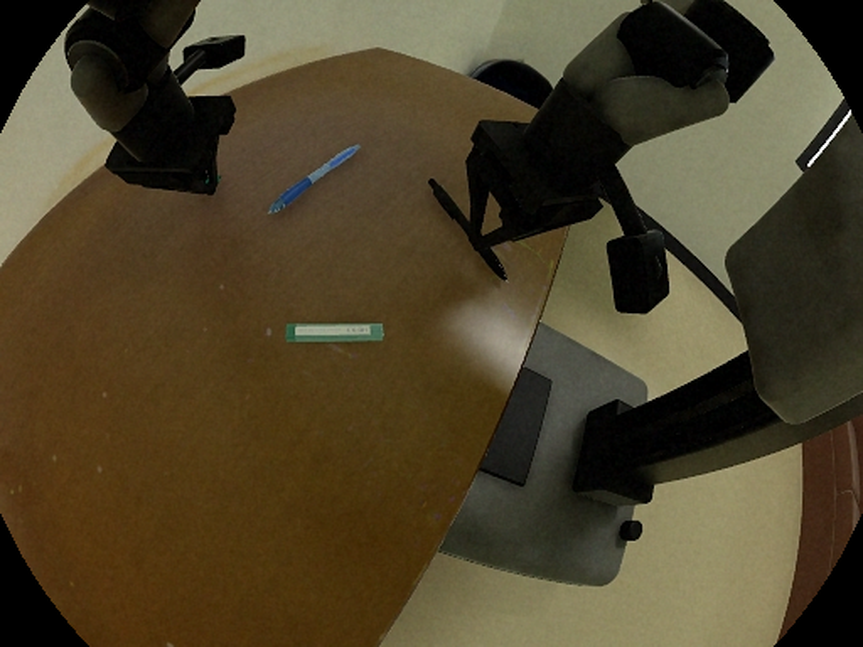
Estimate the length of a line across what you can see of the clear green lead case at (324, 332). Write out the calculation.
Physical span ≈ 6.5 cm
Edges: (286, 332), (382, 332)
Span in the image = 382 - 286 = 96 px
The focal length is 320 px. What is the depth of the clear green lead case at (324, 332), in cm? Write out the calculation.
Distance from the camera = focal length * physical span / span in the image = 320 * 6.5 / 96 = 21.7 cm
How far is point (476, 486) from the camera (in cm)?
43.6
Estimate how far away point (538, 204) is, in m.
0.155
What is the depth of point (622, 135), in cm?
12.7
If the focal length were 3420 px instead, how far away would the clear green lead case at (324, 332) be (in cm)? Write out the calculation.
Distance from the camera = focal length * physical span / span in the image = 3420 * 6.5 / 96 = 231.6 cm
